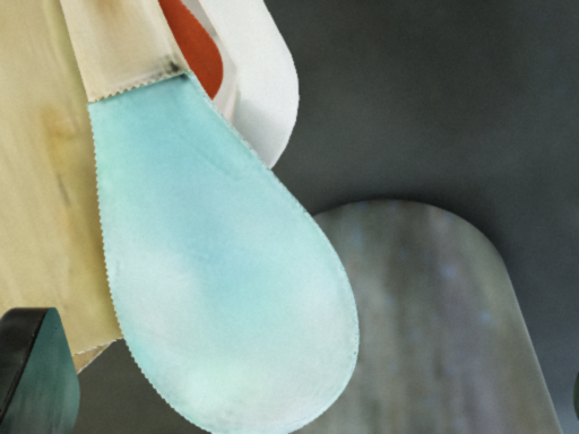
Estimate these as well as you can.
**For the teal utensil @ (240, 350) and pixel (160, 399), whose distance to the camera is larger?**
Farther: pixel (160, 399)

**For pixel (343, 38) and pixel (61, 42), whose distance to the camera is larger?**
Farther: pixel (343, 38)

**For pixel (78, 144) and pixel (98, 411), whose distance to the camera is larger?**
Farther: pixel (98, 411)

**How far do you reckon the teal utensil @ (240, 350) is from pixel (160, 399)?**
About 25.4 cm.

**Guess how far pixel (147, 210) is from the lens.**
Maybe 15.5 cm.

